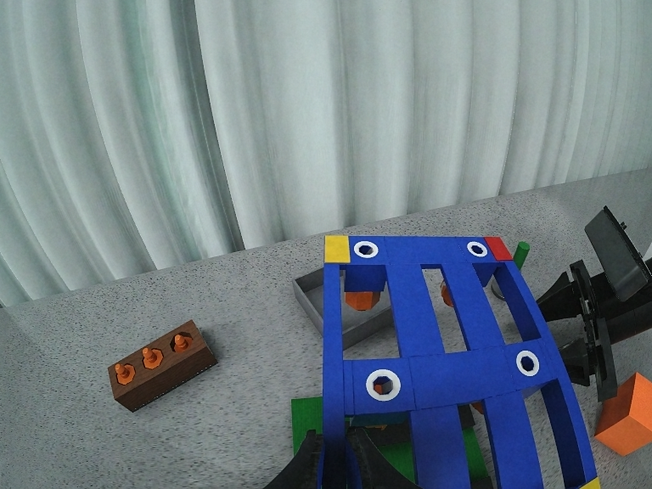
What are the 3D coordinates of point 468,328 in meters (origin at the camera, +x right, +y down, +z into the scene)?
(0.073, 0.043, 0.128)

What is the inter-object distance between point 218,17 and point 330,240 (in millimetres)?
313

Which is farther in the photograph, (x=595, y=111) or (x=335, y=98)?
(x=595, y=111)

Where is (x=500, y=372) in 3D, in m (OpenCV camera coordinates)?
(0.084, 0.061, 0.108)

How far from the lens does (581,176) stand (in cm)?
67.3

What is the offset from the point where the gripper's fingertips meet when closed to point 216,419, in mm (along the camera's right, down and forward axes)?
(-115, 94, 134)

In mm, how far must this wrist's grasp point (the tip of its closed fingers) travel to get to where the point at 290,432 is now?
160

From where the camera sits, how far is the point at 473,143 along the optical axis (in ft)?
1.735

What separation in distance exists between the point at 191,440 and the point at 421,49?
0.619 metres

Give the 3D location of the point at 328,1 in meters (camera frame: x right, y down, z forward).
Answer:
(0.003, -0.317, 0.274)

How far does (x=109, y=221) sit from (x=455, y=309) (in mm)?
507

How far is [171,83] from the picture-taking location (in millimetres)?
290

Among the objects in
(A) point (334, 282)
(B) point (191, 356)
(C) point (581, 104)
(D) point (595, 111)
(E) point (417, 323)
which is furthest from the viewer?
(D) point (595, 111)

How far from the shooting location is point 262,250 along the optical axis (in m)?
0.457

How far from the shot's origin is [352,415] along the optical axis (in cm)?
10.1

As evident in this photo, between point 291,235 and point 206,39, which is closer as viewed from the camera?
point 206,39

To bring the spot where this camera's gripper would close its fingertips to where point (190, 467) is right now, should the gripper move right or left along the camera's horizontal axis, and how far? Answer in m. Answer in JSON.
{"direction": "left", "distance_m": 0.134}

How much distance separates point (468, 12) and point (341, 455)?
558 millimetres

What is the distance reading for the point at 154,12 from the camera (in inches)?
8.88

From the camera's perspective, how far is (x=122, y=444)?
19.8 centimetres

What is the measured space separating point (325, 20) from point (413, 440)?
1.388ft

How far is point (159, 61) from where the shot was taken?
27.2 cm

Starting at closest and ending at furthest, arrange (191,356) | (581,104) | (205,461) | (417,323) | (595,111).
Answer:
(417,323) < (205,461) < (191,356) < (581,104) < (595,111)

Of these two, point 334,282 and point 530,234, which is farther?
point 530,234

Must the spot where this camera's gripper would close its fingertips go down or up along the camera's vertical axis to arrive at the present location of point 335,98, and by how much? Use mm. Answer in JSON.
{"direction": "up", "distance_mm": 291}

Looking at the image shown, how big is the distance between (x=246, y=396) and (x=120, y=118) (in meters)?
0.387

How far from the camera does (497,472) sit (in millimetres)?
74
